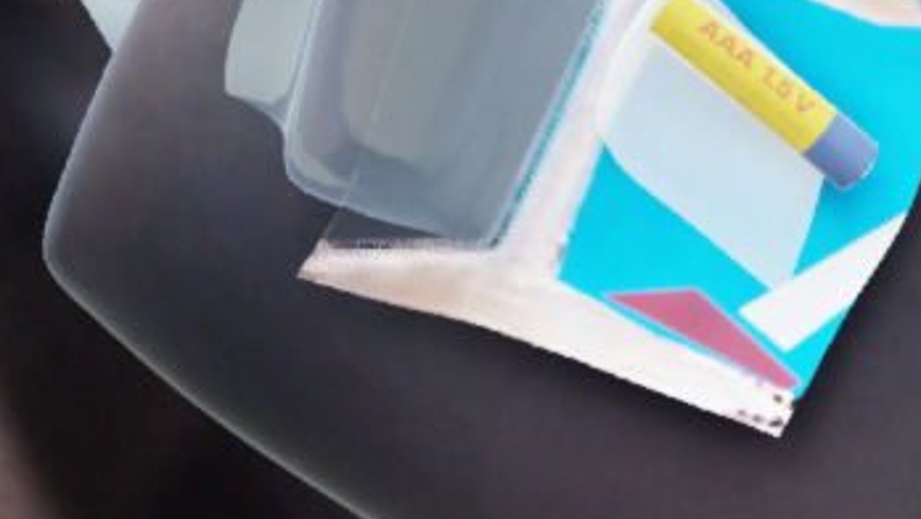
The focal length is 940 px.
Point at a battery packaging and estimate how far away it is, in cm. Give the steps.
Position in the image: (665, 133)
Edge pixels: (619, 42), (817, 202)
Size in the image = sqrt((817 - 619)**2 + (202 - 42)**2) = 255 px
Physical size ~ 4.3 cm
Depth = focal length * physical size / size in the image = 940 * 4.3 / 255 = 15.9 cm
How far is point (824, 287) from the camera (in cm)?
16.6
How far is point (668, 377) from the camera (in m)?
0.17
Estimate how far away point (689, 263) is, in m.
0.17
